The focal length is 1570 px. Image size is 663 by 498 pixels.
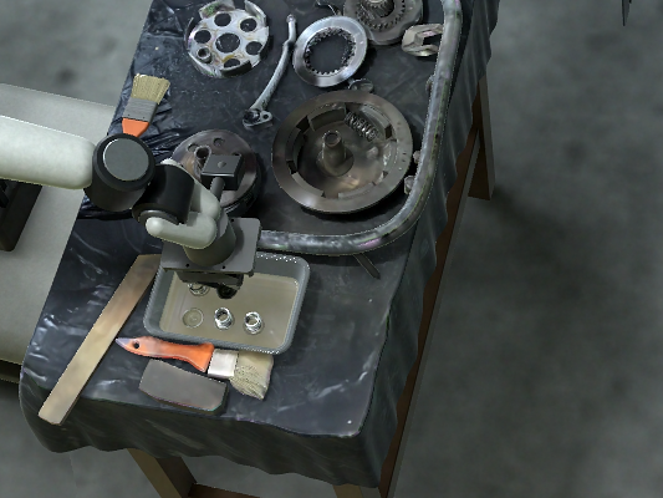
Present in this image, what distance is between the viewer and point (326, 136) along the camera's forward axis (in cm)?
182.7

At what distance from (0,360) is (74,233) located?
0.732 metres

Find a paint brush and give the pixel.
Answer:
(233, 367)

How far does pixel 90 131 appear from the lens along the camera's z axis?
2.617 meters

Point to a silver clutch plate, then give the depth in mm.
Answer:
(259,36), 1965 mm

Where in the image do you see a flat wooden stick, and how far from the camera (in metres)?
(133,283), 1.820 metres

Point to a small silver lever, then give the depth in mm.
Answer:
(263,118), 1894 mm

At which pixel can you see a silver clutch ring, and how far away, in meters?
(316, 32), 1.936 meters

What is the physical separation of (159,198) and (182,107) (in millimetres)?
377

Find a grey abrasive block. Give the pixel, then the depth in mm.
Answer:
[213,395], 1729 mm

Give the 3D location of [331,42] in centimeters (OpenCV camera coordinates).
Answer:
(0.0, -25.6, 194.9)

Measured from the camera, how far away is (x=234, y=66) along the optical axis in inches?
75.79

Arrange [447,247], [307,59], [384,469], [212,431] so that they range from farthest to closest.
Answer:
[447,247]
[384,469]
[307,59]
[212,431]

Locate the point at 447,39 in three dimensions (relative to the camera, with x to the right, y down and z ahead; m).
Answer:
(0.138, -0.251, 1.874)

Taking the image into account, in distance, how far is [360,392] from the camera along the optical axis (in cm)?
172.6

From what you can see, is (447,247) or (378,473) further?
(447,247)

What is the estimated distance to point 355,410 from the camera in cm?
171.8

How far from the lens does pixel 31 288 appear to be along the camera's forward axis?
2492 mm

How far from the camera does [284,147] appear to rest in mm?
1849

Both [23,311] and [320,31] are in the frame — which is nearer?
[320,31]

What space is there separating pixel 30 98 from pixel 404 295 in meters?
1.085

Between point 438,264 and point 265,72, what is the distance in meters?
0.548

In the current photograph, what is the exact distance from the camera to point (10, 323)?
8.096 feet
